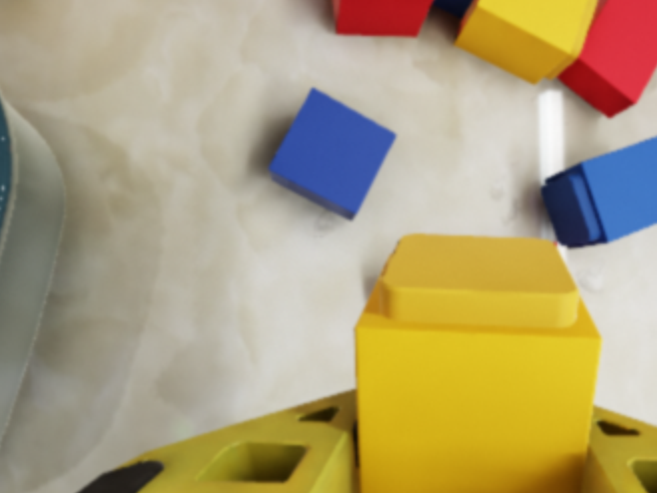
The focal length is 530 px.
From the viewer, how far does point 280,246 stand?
0.20 metres

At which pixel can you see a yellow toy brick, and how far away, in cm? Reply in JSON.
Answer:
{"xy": [524, 374], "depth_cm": 6.3}

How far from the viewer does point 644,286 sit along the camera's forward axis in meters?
0.21

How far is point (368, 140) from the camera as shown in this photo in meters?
0.18

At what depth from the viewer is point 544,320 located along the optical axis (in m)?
0.06

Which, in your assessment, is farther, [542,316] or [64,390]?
[64,390]

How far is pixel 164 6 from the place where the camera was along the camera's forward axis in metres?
0.21

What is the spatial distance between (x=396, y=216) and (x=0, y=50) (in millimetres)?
139

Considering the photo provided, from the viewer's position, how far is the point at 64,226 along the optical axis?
0.20 m

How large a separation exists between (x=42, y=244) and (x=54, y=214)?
11 millimetres

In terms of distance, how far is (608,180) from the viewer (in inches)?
7.01

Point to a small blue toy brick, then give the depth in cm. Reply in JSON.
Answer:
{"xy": [326, 142], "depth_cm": 18.4}

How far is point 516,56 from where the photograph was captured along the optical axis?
19.9cm

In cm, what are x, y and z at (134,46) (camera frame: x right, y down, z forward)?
(-6.1, -6.8, 20.9)

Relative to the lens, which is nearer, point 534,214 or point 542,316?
point 542,316

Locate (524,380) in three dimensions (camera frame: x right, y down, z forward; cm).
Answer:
(2.6, 1.8, 6.4)

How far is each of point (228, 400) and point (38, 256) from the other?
0.239 feet

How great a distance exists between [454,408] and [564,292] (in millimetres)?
21
